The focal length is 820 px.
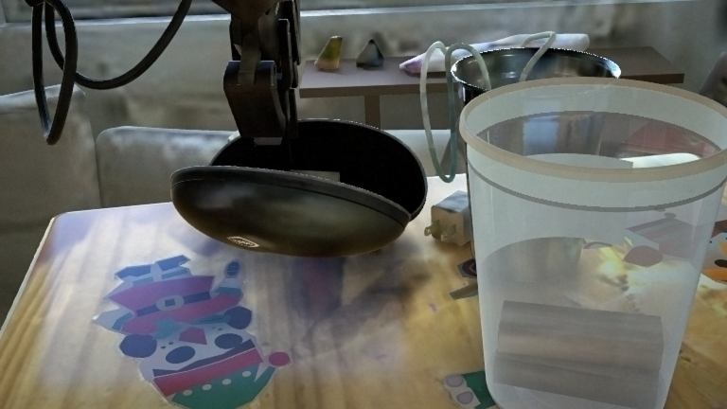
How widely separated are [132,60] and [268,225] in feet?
5.884

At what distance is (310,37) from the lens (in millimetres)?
2121

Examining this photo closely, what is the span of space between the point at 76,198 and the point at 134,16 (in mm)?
731

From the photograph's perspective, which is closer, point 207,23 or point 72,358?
point 72,358

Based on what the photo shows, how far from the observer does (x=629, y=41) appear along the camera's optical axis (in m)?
2.124

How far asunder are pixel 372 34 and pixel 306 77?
24.3 centimetres

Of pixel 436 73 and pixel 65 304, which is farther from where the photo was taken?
pixel 436 73

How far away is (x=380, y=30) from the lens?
211.3cm

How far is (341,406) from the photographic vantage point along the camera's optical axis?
1.291 ft

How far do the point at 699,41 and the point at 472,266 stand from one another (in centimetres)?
186.3

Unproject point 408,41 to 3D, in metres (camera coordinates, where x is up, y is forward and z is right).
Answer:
(0.425, 2.125, 0.117)

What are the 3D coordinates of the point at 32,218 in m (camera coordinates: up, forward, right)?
(-0.027, 1.618, -0.656)

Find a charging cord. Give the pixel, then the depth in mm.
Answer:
[452,118], 516 mm

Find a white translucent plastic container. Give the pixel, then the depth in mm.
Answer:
(610, 285), 318 mm

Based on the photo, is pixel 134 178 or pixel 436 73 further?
pixel 436 73

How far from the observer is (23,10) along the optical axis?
2.158m

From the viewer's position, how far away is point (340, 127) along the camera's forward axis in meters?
0.583

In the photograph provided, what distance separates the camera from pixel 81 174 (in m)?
1.627

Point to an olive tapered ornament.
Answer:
(329, 49)

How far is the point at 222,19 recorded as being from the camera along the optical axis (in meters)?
2.103
